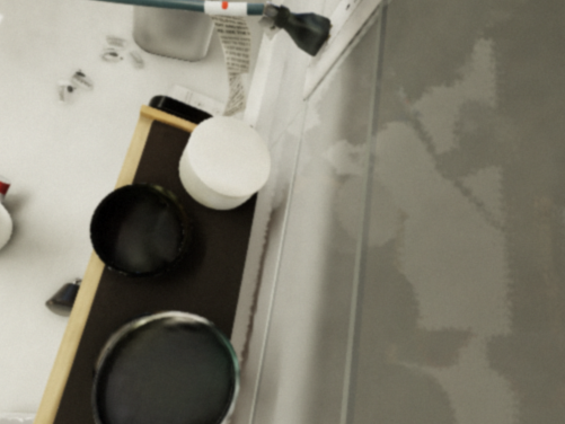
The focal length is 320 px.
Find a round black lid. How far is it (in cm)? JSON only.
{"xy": [151, 228], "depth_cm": 24.4}
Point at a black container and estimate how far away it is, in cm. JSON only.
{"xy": [171, 365], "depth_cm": 15.5}
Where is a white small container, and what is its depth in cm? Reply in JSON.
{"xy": [209, 161], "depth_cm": 23.6}
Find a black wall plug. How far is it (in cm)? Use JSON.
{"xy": [315, 32], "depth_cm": 28.1}
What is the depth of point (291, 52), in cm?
44.1
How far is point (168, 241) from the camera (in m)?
0.246
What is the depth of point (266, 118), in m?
0.428
